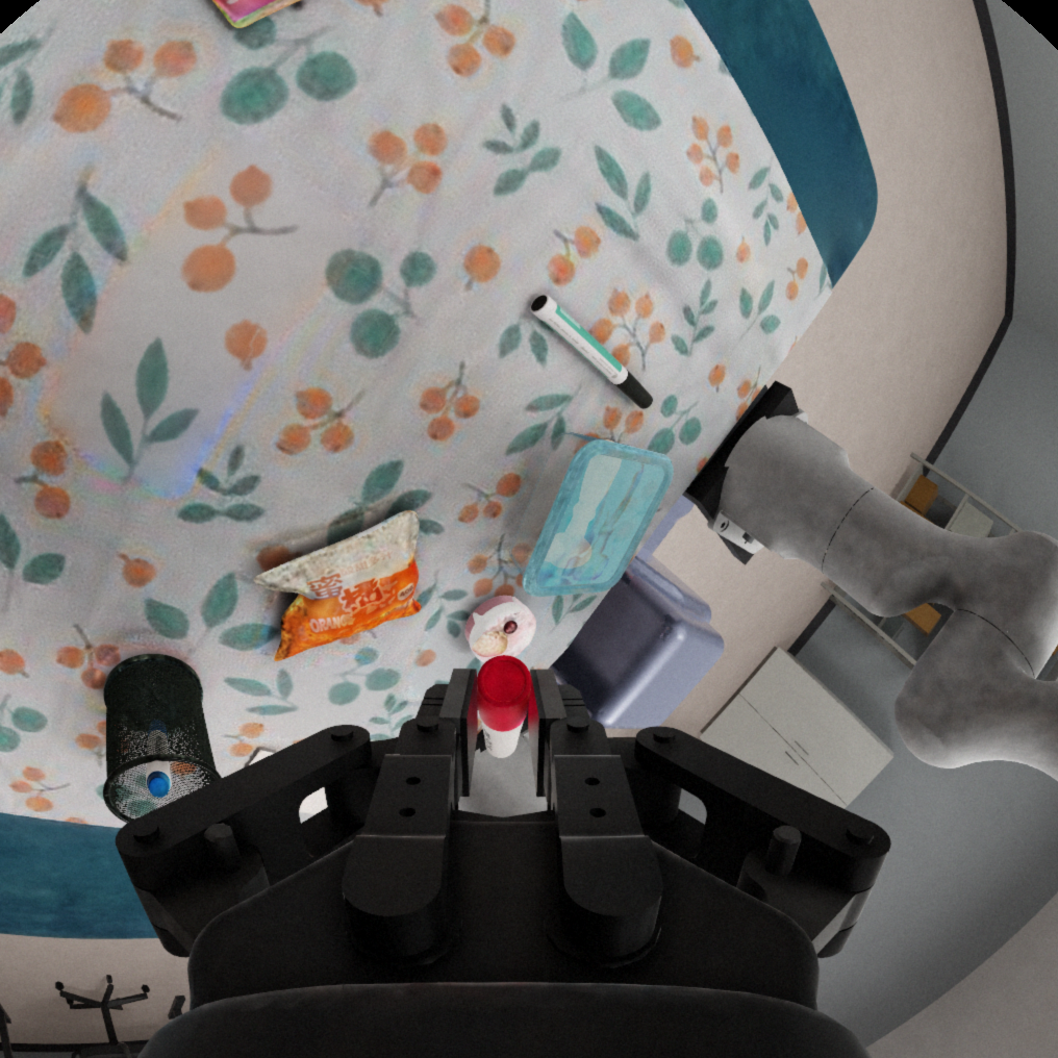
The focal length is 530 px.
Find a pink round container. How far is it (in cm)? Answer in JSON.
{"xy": [503, 632], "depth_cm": 47.7}
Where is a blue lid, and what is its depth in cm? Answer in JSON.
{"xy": [596, 522], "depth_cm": 42.8}
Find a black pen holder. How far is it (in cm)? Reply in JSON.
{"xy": [134, 668], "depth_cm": 31.1}
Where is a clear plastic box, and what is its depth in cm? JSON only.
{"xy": [537, 506], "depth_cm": 42.0}
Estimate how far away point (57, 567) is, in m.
0.247
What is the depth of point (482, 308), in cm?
30.7
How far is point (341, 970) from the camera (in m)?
0.049
